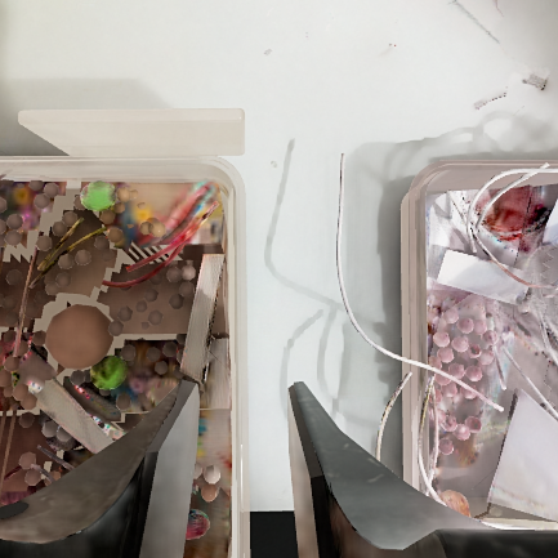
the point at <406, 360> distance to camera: 16.1 cm.
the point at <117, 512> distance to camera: 7.7 cm.
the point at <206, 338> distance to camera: 17.8 cm.
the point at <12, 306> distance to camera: 17.8 cm.
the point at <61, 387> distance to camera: 18.2 cm.
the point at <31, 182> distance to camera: 17.9 cm.
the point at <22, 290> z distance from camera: 18.1 cm.
